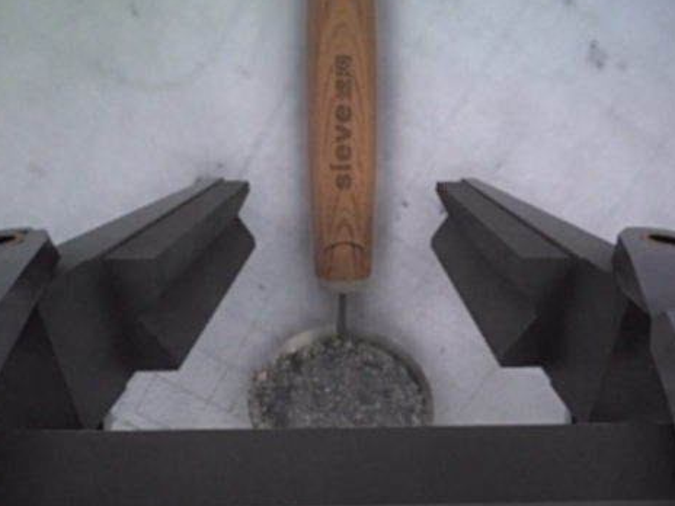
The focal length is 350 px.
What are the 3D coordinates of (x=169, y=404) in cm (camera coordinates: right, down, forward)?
(-6.8, 6.1, 15.0)

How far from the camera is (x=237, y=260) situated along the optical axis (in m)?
0.095

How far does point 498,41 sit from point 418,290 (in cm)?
9.1

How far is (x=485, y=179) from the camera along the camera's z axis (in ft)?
0.409

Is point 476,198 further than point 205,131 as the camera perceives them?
No

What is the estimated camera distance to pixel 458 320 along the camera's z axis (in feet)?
0.453

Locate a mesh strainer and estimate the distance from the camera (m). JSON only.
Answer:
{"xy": [328, 55], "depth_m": 0.100}

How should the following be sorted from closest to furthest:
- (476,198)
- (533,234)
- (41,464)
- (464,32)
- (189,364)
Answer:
(41,464) → (533,234) → (476,198) → (464,32) → (189,364)

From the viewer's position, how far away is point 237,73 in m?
0.118

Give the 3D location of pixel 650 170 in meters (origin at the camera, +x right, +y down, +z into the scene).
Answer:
(0.115, -0.031, 0.122)

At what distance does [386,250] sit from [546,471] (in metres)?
0.112

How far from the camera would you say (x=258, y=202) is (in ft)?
0.422

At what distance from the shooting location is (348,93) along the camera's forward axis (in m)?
0.103

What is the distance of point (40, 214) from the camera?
13.2cm

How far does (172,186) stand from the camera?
128 mm

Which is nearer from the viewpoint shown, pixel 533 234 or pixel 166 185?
pixel 533 234

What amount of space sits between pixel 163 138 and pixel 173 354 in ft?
0.298

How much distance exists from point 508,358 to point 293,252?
88 mm
